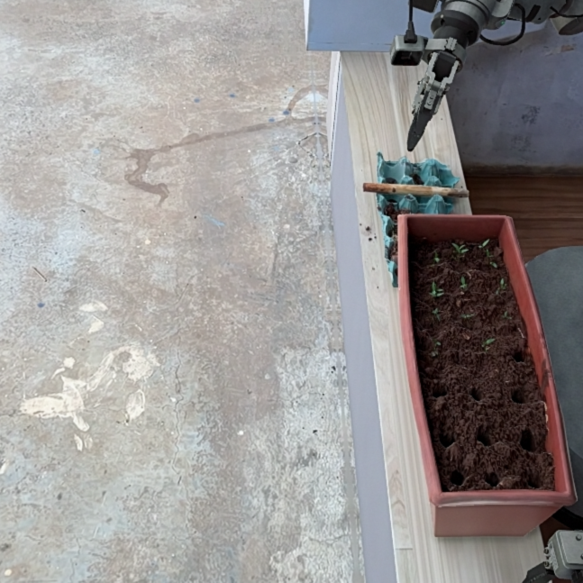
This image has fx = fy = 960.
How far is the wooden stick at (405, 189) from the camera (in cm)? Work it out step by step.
Actual size ~ 19.4 cm
Opposite edges: (362, 186), (468, 194)
Size in the image = sqrt((468 - 362)**2 + (194 - 186)**2) = 106 px
Distance = focal length * actual size / size in the image = 960 * 19.4 / 106 = 175.7 cm
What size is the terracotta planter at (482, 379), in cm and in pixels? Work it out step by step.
Actual size ~ 49.6 cm
Opposite edges: (455, 214), (508, 535)
Size in the image = sqrt((508 - 455)**2 + (535 - 214)**2) = 325 px
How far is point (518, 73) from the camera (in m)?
2.325
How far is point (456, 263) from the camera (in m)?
1.525
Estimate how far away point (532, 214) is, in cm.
247.5
